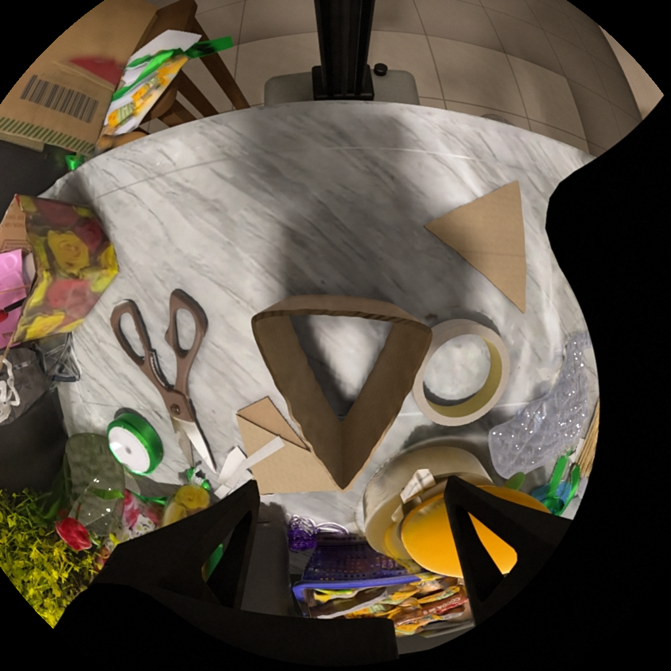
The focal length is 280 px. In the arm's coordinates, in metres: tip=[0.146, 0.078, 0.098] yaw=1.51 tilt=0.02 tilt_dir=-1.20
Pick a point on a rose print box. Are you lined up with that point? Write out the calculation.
Rose print box: pixel (58, 244)
Spot straight below the gripper: (347, 382)
Error right in the picture ≈ -0.251 m
Error up in the picture ≈ 0.140 m
Picture right, in the arm's axes = (cos(yaw), sin(yaw)) = (cos(1.51), sin(1.51)) = (0.061, 0.998)
Picture up, in the arm's axes = (-sin(yaw), cos(yaw)) = (-0.998, 0.061)
Move = error right × picture right + error up × picture up = -0.251 × (0.061, 0.998) + 0.140 × (-0.998, 0.061) = (-0.155, -0.242) m
New position = tip + move = (0.146, 0.078) + (-0.155, -0.242) = (-0.009, -0.164) m
Distance to move = √((-0.155)² + (-0.242)²) = 0.287 m
Lined up (within 0.02 m)? 0.287 ≥ 0.02, so no
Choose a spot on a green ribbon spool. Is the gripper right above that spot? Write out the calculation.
Green ribbon spool: pixel (131, 438)
Spot straight below the gripper: (347, 382)
Error right in the picture ≈ -0.237 m
Error up in the picture ≈ -0.070 m
Picture right, in the arm's axes = (cos(yaw), sin(yaw)) = (cos(1.51), sin(1.51)) = (0.061, 0.998)
Picture up, in the arm's axes = (-sin(yaw), cos(yaw)) = (-0.998, 0.061)
Move = error right × picture right + error up × picture up = -0.237 × (0.061, 0.998) + (-0.070) × (-0.998, 0.061) = (0.055, -0.241) m
New position = tip + move = (0.146, 0.078) + (0.055, -0.241) = (0.201, -0.163) m
Distance to move = √(0.055² + (-0.241)²) = 0.247 m
Lined up (within 0.02 m)? 0.247 ≥ 0.02, so no
